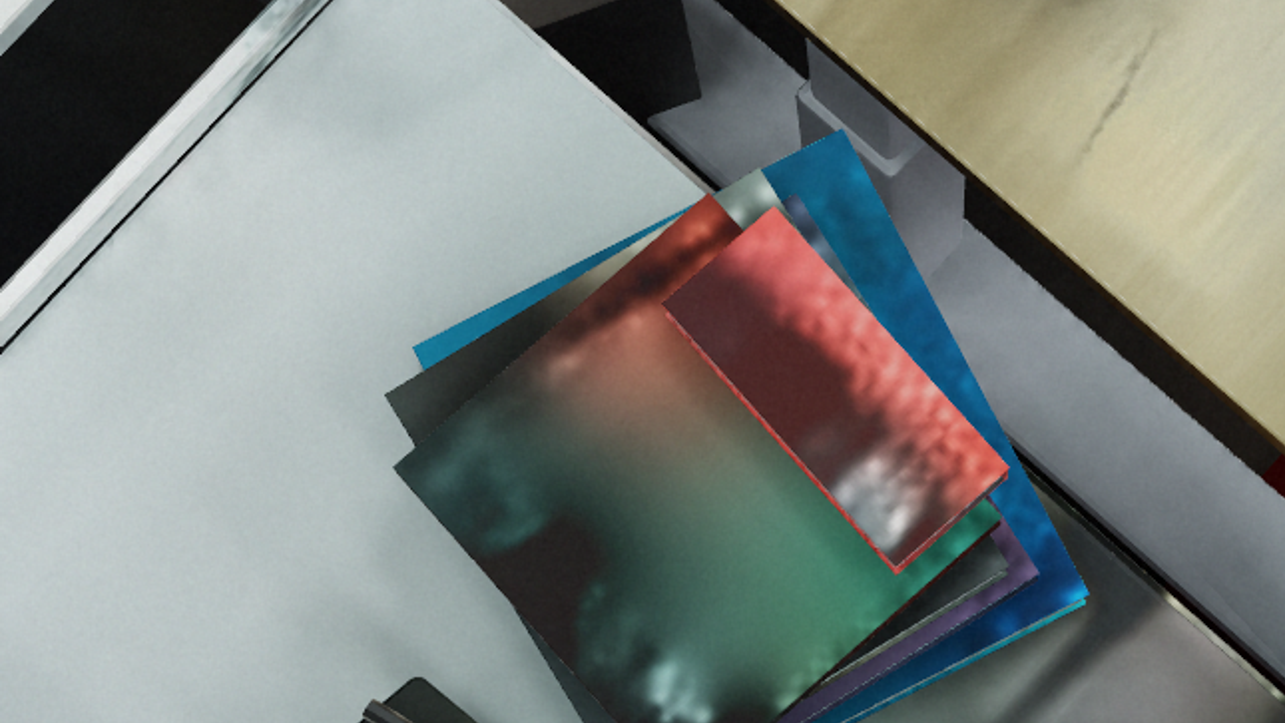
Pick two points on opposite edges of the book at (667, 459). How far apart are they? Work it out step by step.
True size: about 18.0 cm
Edge pixels: (552, 328), (845, 661)
Size in the image = sqrt((845 - 552)^2 + (661 - 328)^2) = 444 px
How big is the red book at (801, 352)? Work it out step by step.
True size: about 14.4 cm
Edge pixels: (715, 255), (954, 523)
Size in the image = sqrt((954 - 715)^2 + (523 - 255)^2) = 359 px
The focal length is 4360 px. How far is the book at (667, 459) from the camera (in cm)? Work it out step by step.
Depth = focal length * true size / size in the image = 4360 * 18.0 / 444 = 176.8 cm
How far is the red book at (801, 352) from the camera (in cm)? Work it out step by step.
Depth = focal length * true size / size in the image = 4360 * 14.4 / 359 = 174.9 cm
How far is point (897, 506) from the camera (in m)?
1.720
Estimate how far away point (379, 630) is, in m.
1.861
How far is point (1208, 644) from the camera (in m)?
1.848
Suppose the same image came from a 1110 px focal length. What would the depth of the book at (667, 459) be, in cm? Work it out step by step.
Depth = focal length * true size / size in the image = 1110 * 18.0 / 444 = 45.0 cm
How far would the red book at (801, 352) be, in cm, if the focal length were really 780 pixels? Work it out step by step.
Depth = focal length * true size / size in the image = 780 * 14.4 / 359 = 31.3 cm
